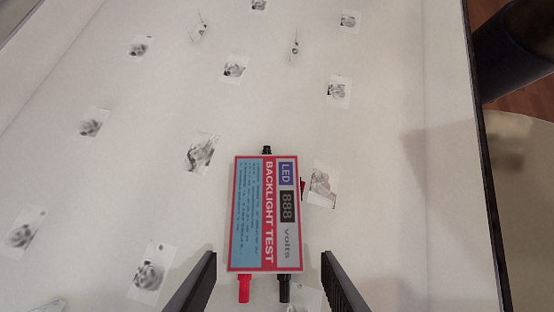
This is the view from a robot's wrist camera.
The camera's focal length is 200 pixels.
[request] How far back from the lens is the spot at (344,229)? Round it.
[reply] 7 inches.
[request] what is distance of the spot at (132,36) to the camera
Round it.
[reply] 10 inches.
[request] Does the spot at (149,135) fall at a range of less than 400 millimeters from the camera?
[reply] Yes.
